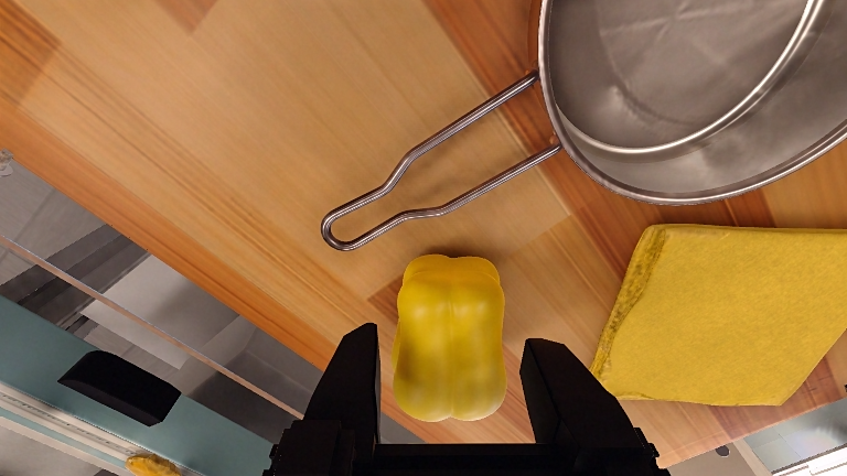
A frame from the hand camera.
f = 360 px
From the wrist cam's viewpoint, getting the tool on the saucepan seen at column 693, row 110 means going up.
Relative to where the gripper currently aims, pixel column 598, row 55 lies 0.045m right and 0.095m up.
In the end effector frame, the vertical misalignment between the approach axis and pixel column 678, row 36 is 0.100m up.
